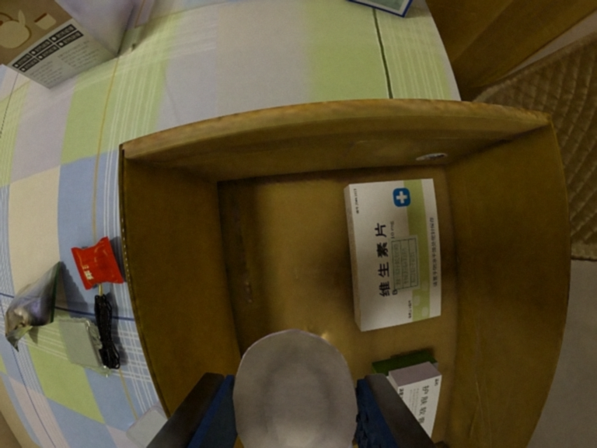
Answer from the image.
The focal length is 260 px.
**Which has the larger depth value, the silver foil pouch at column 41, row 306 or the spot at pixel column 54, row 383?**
the spot at pixel column 54, row 383

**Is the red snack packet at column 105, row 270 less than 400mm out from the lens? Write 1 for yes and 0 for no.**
1

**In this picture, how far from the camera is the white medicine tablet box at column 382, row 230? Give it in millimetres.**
about 185mm

